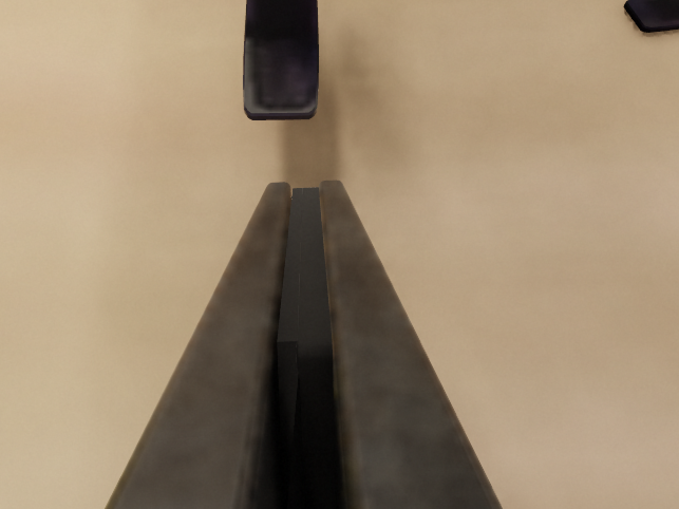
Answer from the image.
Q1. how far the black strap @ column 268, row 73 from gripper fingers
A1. Right now, the black strap @ column 268, row 73 is 5.6 centimeters from the gripper tips.

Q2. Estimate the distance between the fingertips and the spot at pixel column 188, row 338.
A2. From the end effector fingertips to the spot at pixel column 188, row 338 it is 6.5 centimeters.

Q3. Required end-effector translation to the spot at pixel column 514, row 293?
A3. The fingertips will meet the spot at pixel column 514, row 293 after a gripper-frame move of 6.2 centimeters to the right, 3.1 centimeters down and 4.9 centimeters forward.

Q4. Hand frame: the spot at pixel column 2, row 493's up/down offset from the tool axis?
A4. Viewed through the wrist-mounted camera, the spot at pixel column 2, row 493 is displaced vertically from the gripper's boresight by 6.8 centimeters down.

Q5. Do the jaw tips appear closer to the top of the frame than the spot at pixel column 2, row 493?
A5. Yes.

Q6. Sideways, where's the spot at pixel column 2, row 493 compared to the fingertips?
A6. The side offset from the fingertips to the spot at pixel column 2, row 493 works out to 7.7 centimeters to the left.

